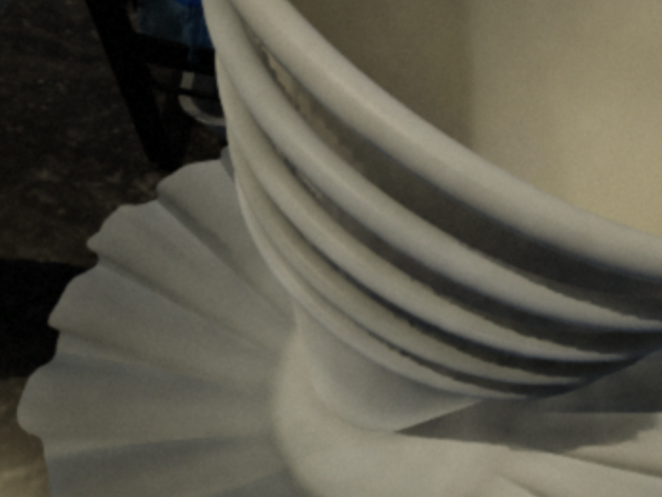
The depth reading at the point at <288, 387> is 16.0cm.
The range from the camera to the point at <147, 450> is 11.2cm.
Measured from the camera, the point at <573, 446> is 12.3cm away.
